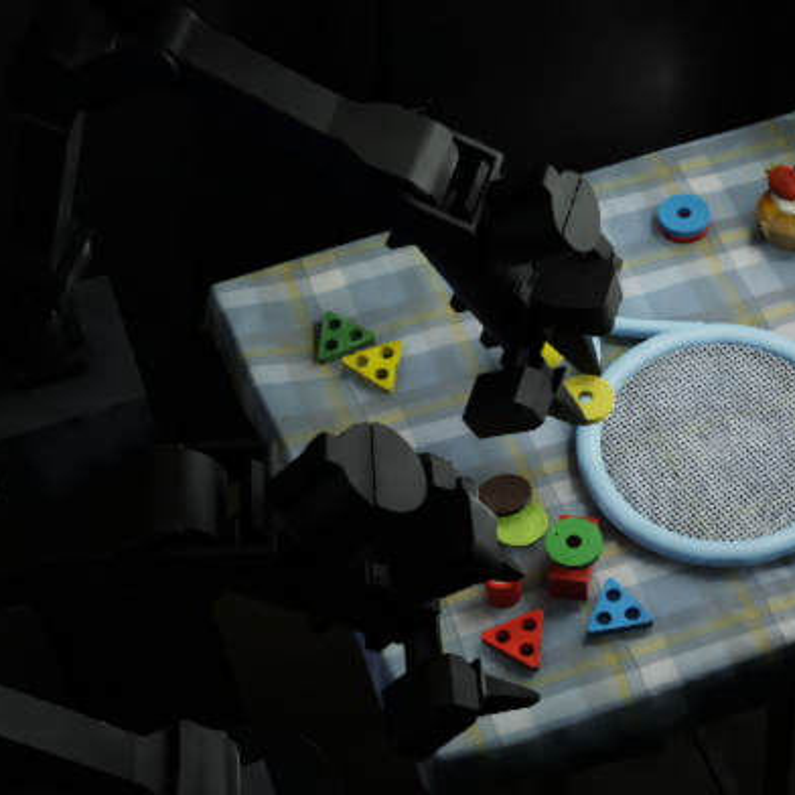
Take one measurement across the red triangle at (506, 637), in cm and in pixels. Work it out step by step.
True size: about 4.6 cm
Edge pixels: (481, 635), (541, 641)
Apparent size = sqrt((541 - 481)^2 + (641 - 635)^2) = 60 px
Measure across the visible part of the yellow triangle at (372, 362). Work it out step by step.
True size: about 4.2 cm
Edge pixels: (349, 357), (397, 369)
Apparent size = sqrt((397 - 349)^2 + (369 - 357)^2) = 49 px
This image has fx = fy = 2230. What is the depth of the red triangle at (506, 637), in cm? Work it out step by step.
Distance from the camera = focal length * true size / apparent size = 2230 * 4.6 / 60 = 171.0 cm
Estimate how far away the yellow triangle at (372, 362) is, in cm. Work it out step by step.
Distance from the camera = focal length * true size / apparent size = 2230 * 4.2 / 49 = 191.1 cm
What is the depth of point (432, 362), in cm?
184.4
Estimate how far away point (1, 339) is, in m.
1.77
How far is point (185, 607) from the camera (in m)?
2.09
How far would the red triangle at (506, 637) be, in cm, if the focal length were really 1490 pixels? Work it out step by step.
Distance from the camera = focal length * true size / apparent size = 1490 * 4.6 / 60 = 114.2 cm
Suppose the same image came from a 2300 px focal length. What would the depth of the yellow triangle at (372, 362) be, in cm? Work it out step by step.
Distance from the camera = focal length * true size / apparent size = 2300 * 4.2 / 49 = 197.1 cm
